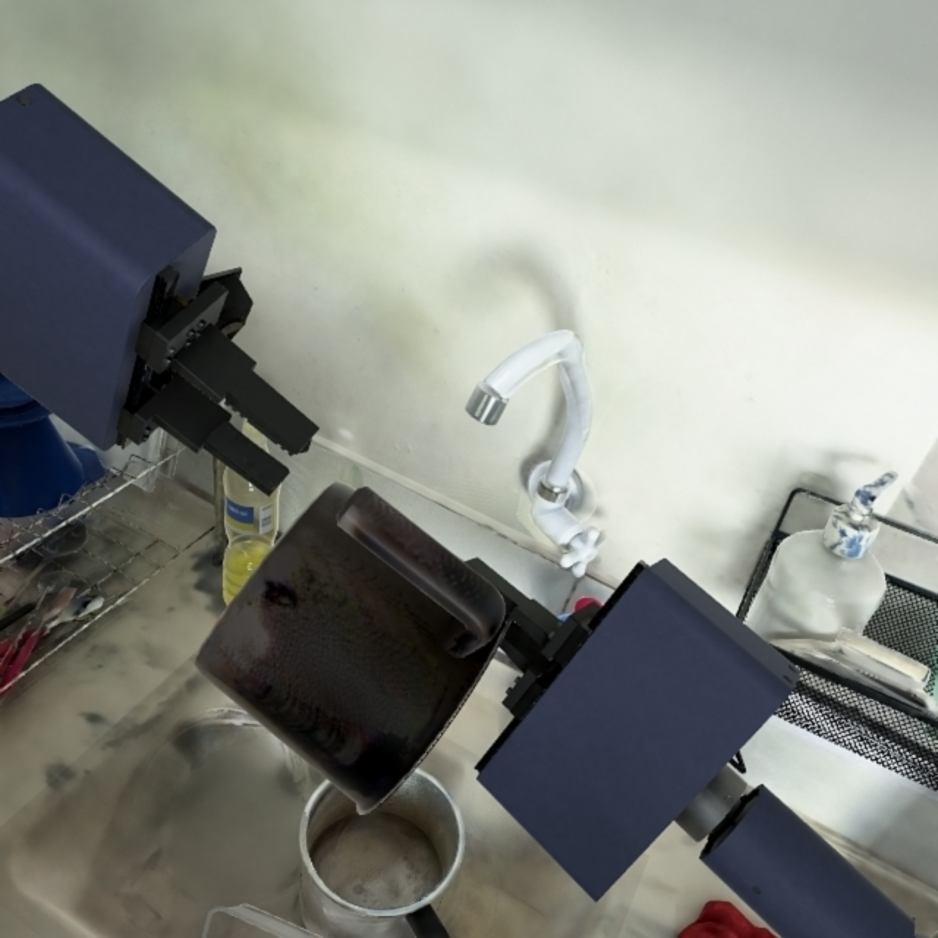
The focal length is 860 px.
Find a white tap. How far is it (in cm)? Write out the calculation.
Position in the image: (564, 518)
Edge pixels: (538, 526), (588, 476)
Apparent span = sqrt((588 - 538)^2 + (526 - 476)^2) = 71 px
True span: about 6.7 cm
Distance from the camera = focal length * true span / apparent span = 860 * 6.7 / 71 = 81.2 cm
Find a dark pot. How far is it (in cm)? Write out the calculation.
Position in the image: (295, 644)
Edge pixels: (260, 561), (452, 721)
Apparent span = sqrt((452 - 260)^2 + (721 - 561)^2) = 250 px
True span: about 12.1 cm
Distance from the camera = focal length * true span / apparent span = 860 * 12.1 / 250 = 41.6 cm
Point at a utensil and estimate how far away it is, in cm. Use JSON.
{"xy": [65, 598], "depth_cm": 92.2}
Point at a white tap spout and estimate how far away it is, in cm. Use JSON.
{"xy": [510, 368], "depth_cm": 56.0}
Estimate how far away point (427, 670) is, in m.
0.42
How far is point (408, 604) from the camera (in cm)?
43.2
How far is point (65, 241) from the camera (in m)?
0.31
